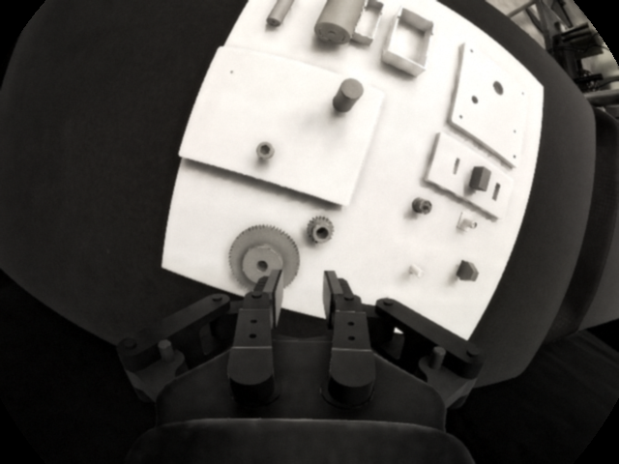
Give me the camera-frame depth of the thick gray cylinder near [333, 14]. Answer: approx. 14.0 cm
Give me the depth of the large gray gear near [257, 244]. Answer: approx. 20.1 cm
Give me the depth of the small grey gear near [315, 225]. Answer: approx. 19.2 cm
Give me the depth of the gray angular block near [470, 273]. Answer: approx. 20.7 cm
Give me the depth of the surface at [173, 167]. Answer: approx. 19.7 cm
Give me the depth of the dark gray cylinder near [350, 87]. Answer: approx. 14.0 cm
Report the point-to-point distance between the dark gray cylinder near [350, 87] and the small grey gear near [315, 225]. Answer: approx. 10.7 cm
